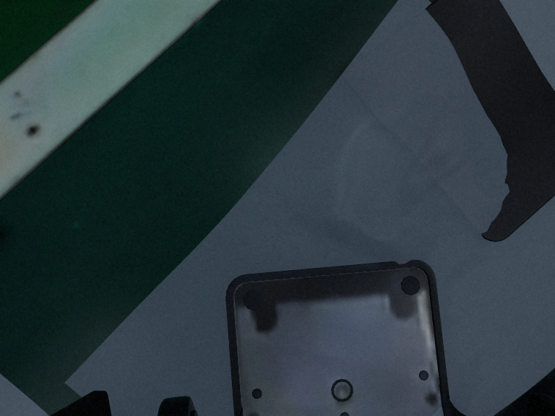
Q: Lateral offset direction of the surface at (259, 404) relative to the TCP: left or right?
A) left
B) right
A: A)
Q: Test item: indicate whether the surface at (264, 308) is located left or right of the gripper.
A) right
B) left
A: B)
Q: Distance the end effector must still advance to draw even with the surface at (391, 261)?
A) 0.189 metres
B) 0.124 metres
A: A)
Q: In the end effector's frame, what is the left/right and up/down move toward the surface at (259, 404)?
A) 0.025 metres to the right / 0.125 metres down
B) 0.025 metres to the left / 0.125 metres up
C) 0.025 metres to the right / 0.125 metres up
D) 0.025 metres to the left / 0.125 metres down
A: D)
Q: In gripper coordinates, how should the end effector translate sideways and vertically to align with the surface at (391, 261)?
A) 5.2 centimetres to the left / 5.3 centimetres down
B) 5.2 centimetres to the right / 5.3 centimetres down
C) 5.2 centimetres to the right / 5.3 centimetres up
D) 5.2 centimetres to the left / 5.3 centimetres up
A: B)
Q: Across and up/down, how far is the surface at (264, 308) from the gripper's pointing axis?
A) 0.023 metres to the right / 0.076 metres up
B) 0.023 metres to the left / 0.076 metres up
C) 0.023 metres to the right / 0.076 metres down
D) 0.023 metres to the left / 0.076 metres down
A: D)
